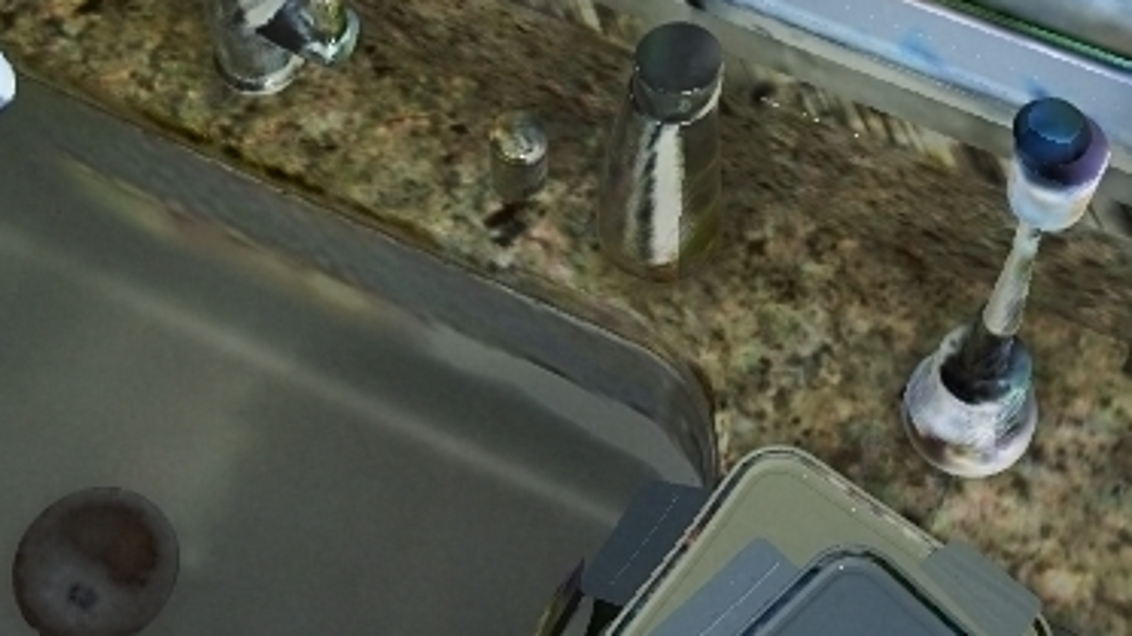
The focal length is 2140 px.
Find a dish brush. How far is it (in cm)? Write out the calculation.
Pixel: (941, 391)
Opposite edges: (909, 383), (1037, 420)
Size in the image = sqrt((1037 - 909)**2 + (420 - 383)**2) = 133 px
Actual size ~ 7.0 cm
Distance = focal length * actual size / size in the image = 2140 * 7.0 / 133 = 112.6 cm
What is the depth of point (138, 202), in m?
1.443
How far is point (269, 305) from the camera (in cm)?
146.6
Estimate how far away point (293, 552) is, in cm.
142.0
